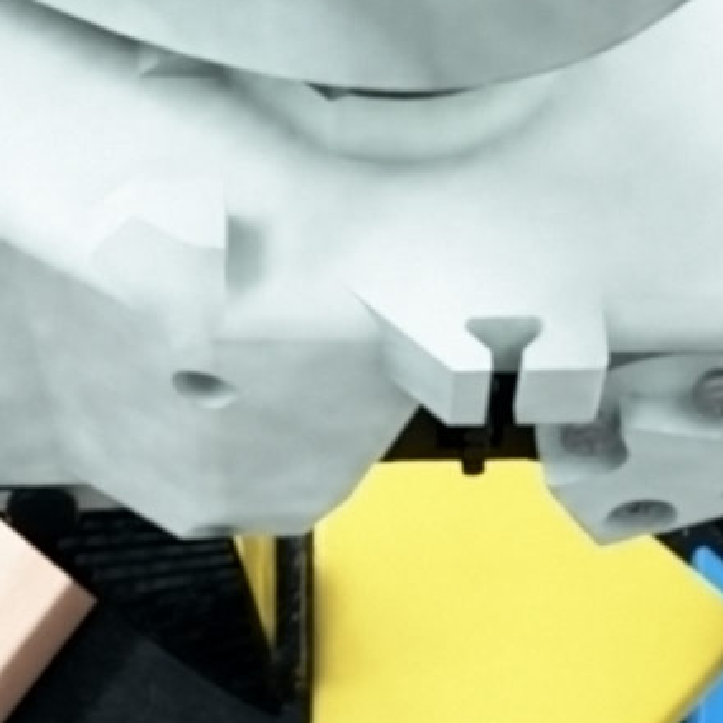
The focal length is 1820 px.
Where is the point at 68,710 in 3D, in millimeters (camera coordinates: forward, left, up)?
(258, 41, -49)

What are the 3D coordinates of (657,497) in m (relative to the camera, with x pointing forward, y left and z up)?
(0.130, -0.021, -0.010)

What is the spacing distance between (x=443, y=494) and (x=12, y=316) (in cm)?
9.4

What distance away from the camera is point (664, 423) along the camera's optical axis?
0.12m

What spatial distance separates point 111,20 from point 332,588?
99 millimetres

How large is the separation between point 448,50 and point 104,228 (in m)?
0.03

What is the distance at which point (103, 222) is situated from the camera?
0.11 m

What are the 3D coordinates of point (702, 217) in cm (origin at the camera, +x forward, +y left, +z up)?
(11.6, -2.2, 0.9)

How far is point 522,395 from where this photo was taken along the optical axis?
0.11m

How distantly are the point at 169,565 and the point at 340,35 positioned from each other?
0.08 metres

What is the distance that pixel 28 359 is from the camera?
128 millimetres

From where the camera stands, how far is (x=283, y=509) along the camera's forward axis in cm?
13.0

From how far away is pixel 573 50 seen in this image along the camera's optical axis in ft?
0.31

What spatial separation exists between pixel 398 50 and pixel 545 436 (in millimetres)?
37

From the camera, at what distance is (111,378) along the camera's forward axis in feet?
0.41

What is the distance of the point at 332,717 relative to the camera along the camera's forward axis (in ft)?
0.64

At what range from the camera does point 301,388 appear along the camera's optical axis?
11.8 cm
